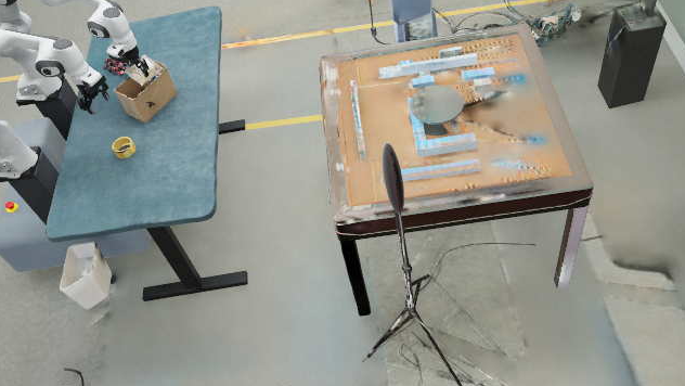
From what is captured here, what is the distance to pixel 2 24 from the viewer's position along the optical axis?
2983 mm

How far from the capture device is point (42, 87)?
318.8cm

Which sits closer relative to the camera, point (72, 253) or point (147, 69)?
point (147, 69)

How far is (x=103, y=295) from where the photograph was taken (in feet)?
11.014

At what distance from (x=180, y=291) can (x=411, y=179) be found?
4.638ft

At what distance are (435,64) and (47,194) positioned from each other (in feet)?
6.184

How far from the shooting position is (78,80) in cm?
258.2

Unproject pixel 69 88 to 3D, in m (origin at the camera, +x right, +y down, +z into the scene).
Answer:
(-1.397, -0.536, 3.355)

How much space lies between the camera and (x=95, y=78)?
2583 millimetres

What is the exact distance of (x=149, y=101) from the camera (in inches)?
117.70

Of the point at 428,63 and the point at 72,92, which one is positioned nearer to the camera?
the point at 428,63

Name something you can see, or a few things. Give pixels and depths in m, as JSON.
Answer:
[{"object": "bin", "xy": [92, 284], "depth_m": 3.246}, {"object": "cardboard box", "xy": [168, 90], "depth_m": 3.067}, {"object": "mahjong tiles", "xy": [476, 74], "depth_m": 2.886}]

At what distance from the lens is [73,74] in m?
2.563

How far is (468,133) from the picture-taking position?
2.647 m

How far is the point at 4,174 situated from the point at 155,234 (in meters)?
0.723

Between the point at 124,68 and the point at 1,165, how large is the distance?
74.1 centimetres

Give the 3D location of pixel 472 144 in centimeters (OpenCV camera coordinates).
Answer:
(52.2, -19.4, 263.2)

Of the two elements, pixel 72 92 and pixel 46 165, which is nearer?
pixel 46 165
